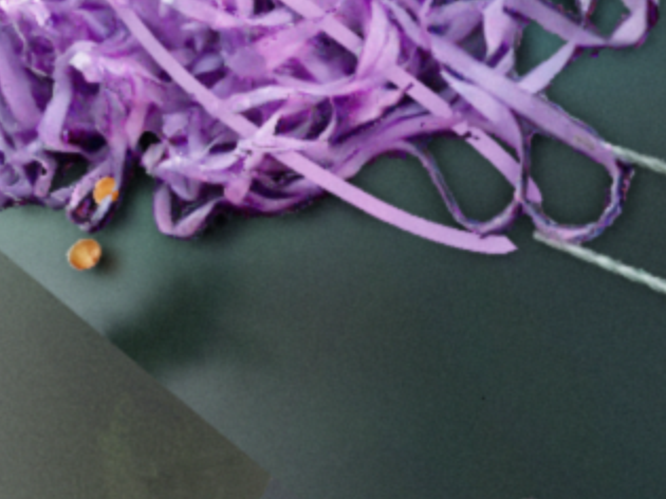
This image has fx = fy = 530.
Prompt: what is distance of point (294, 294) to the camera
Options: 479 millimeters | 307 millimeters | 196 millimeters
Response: 307 millimeters

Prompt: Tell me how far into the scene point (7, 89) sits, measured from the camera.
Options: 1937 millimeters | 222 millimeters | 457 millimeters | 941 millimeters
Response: 457 millimeters

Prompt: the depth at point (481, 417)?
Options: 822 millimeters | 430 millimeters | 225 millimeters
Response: 225 millimeters

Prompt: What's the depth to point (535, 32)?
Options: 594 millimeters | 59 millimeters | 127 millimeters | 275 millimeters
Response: 275 millimeters

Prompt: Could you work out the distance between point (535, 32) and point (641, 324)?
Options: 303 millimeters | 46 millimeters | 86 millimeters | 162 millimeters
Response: 162 millimeters

